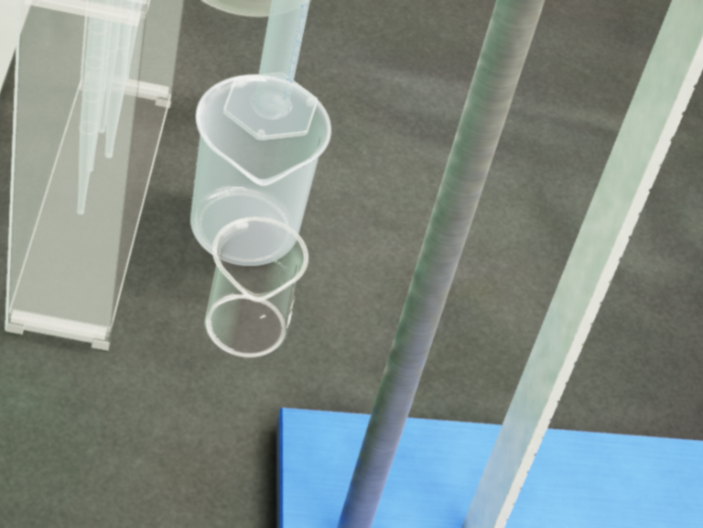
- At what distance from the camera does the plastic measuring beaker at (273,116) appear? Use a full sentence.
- The camera is separated from the plastic measuring beaker at (273,116) by 75.1 cm.
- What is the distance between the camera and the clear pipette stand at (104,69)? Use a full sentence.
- The clear pipette stand at (104,69) sits 59.9 cm from the camera.
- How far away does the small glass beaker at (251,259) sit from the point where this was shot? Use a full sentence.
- The distance from the camera to the small glass beaker at (251,259) is 72.5 cm.
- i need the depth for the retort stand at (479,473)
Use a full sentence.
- In this image, the depth of the retort stand at (479,473) is roughly 68.8 cm.
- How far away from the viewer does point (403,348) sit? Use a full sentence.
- Point (403,348) sits 55.7 cm from the camera.
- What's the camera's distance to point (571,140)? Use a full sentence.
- The distance between the lens and point (571,140) is 84.4 cm.
